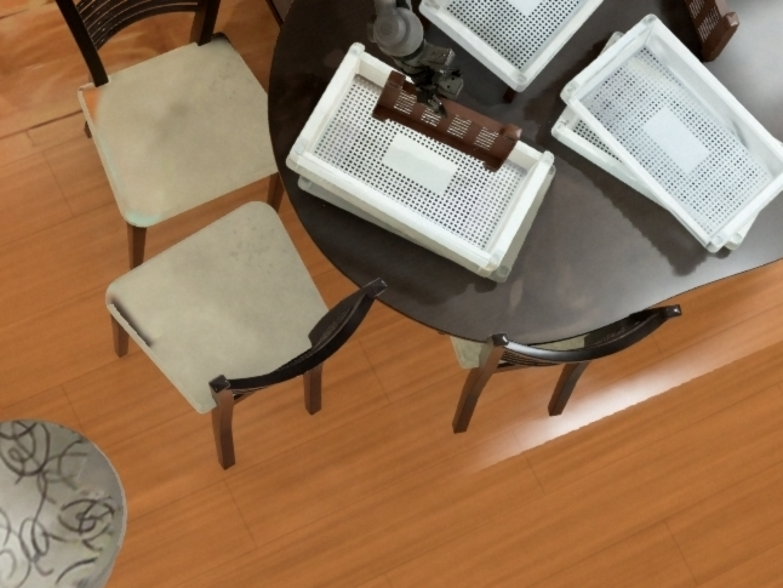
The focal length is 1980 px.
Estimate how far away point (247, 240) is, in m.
4.658
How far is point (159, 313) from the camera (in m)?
4.565
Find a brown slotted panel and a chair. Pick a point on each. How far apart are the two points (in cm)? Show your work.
Brown slotted panel: at (382, 104), depth ≈ 427.4 cm
Chair: at (211, 296), depth ≈ 460.0 cm
Gap in the image plane ≈ 59.2 cm
Depth gap = 460.0 − 427.4 = 32.6 cm
Distance = √(gap in the image plane² + depth gap²) = √(59.2² + 32.6²) = 67.6 cm
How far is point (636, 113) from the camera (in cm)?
459.2
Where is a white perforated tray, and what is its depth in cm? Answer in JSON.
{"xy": [450, 22], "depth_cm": 448.2}
